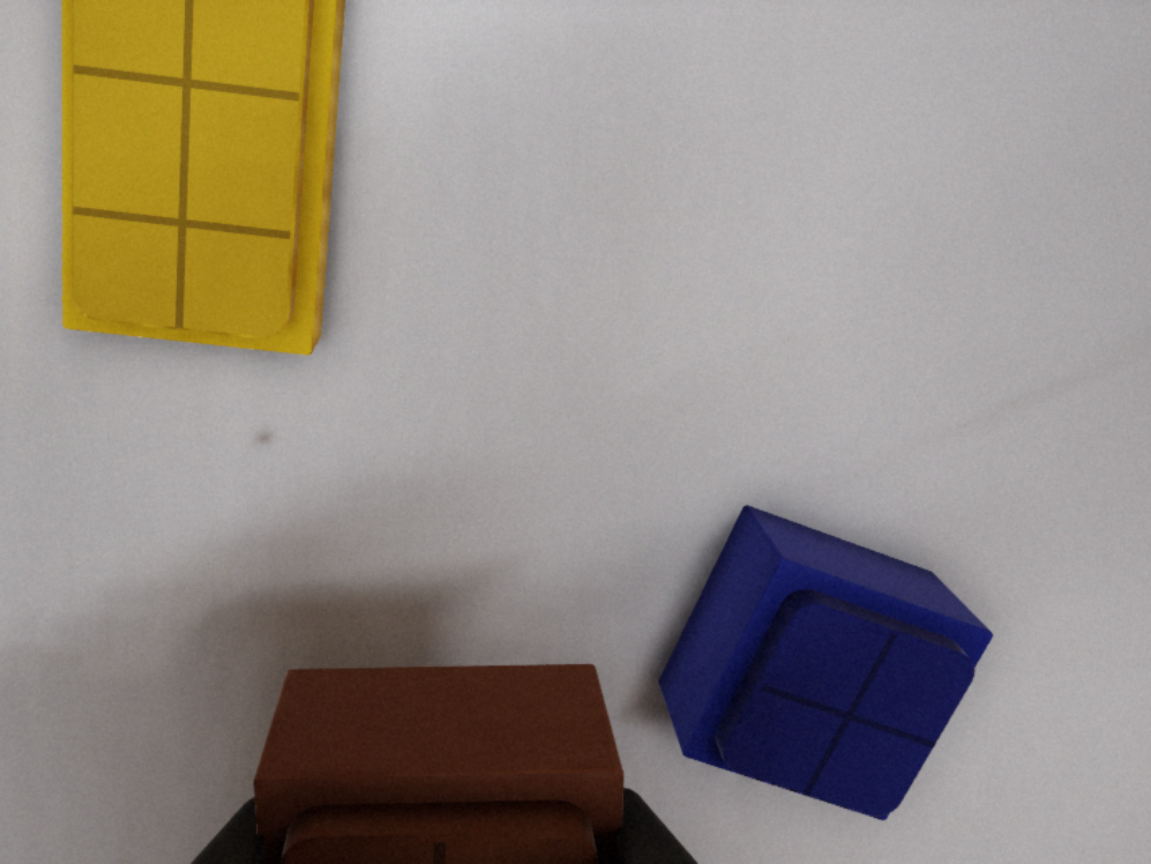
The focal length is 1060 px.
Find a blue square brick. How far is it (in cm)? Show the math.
Pixel: (815, 675)
Endpoints: (688, 620), (951, 715)
Span in the image = √((951 − 688)² + (715 − 620)²) = 280 px
Actual span ≈ 3.7 cm
Distance = focal length × actual span ÷ span in the image = 1060 × 3.7 ÷ 280 = 14.0 cm
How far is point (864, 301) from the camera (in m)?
0.15
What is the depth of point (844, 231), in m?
0.14
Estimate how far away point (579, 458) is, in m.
0.15
